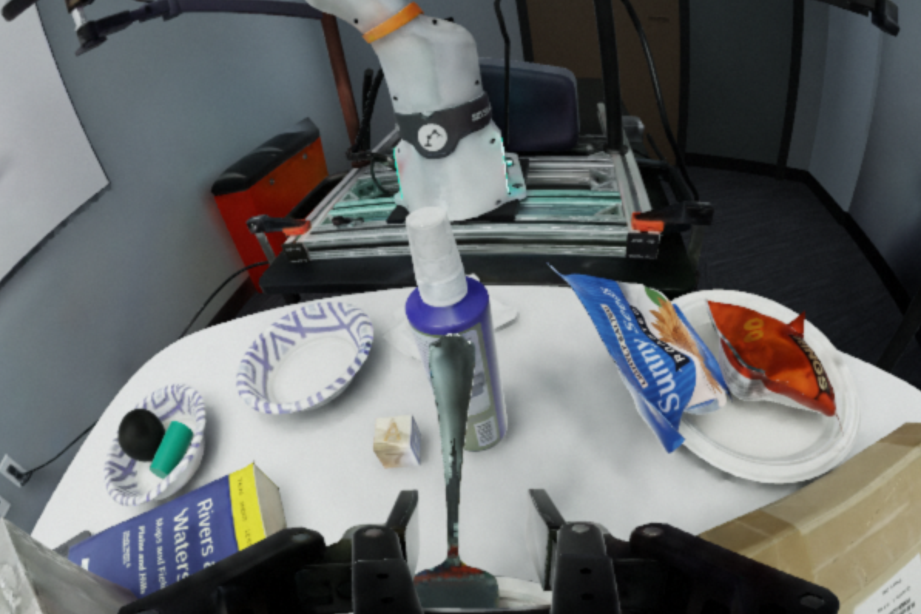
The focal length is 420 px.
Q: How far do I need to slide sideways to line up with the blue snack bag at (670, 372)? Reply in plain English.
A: Should be 5.1 inches to the right.
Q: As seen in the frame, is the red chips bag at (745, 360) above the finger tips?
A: Yes.
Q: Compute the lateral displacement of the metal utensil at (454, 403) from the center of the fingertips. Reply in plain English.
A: Approximately 0.3 inches to the left.
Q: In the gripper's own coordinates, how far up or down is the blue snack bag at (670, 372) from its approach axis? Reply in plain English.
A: The TCP, moving up or down in the tool frame to center on the blue snack bag at (670, 372), needs to go 1.7 inches up.
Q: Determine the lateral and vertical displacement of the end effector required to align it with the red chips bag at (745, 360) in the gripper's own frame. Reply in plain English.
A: Translate 8.8 inches to the right and 1.9 inches up.
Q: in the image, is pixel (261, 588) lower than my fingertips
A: Yes.
